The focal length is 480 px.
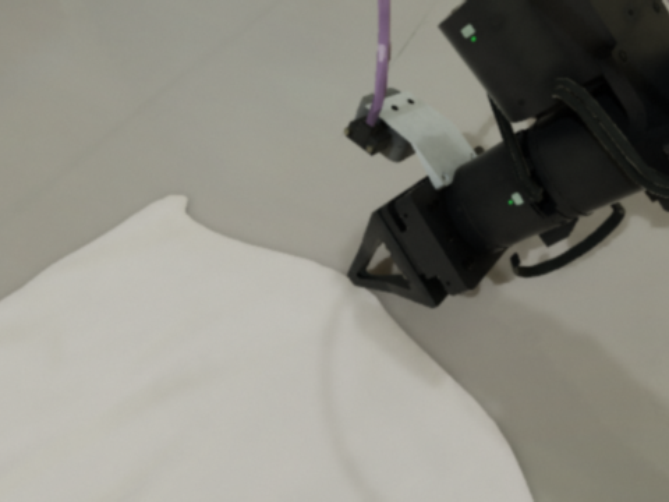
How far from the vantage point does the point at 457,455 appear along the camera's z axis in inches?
11.54

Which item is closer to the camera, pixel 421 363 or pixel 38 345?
pixel 421 363

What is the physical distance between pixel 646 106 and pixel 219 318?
29.5 cm

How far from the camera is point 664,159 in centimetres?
17.2

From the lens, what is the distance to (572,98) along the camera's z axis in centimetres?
18.2

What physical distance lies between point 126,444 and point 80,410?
4.4 centimetres

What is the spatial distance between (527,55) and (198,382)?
0.926ft

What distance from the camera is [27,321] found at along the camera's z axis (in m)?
0.382

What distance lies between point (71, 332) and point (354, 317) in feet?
0.689

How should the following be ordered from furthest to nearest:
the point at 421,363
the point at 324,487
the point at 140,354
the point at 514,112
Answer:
1. the point at 140,354
2. the point at 421,363
3. the point at 324,487
4. the point at 514,112

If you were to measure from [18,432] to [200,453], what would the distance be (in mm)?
124

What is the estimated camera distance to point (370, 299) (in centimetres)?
36.0

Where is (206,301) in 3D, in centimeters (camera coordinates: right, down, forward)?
(-9.5, 3.8, 37.0)

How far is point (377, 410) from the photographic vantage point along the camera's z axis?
0.312m

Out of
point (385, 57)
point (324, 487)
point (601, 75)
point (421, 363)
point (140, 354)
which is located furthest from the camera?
point (140, 354)

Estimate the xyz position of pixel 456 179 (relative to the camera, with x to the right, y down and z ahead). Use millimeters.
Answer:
(71, -42, 273)

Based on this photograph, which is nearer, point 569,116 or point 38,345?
point 569,116

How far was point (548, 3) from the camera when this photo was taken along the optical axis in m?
0.182

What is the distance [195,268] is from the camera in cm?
38.8

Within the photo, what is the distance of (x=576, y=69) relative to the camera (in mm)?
193

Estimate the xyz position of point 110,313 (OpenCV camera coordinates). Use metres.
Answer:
(-0.167, 0.047, 0.373)

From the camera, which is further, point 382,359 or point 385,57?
point 382,359

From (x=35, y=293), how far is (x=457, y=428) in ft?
1.096
